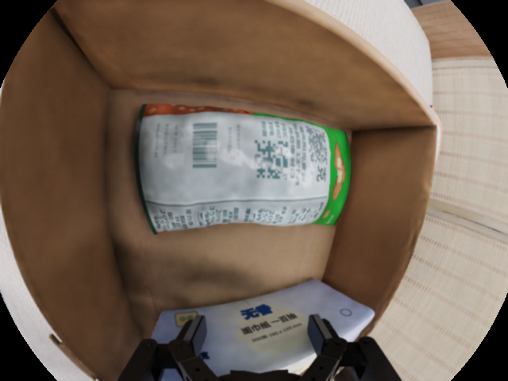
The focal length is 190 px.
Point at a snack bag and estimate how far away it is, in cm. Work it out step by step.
Location: (306, 186)
Opposite edges: (242, 109), (242, 223)
Size in pixels = 223 - 109 = 114 px
True size ≈ 8.1 cm
Depth = focal length * true size / size in pixels = 190 * 8.1 / 114 = 13.5 cm
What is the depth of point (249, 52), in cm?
7.4
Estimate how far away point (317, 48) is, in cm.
6.4
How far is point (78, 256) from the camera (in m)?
0.068
